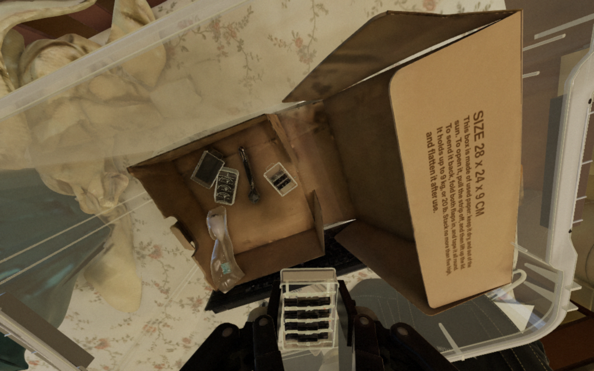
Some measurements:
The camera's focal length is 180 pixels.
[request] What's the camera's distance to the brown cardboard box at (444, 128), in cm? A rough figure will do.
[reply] 13 centimeters
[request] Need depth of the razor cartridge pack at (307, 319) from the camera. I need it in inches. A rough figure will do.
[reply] 6 inches
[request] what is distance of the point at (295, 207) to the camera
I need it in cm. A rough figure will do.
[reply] 42 centimeters
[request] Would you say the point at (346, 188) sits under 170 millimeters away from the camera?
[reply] no
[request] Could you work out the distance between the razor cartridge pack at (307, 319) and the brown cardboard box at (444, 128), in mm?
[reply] 183 millimeters
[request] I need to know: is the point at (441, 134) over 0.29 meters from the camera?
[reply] no
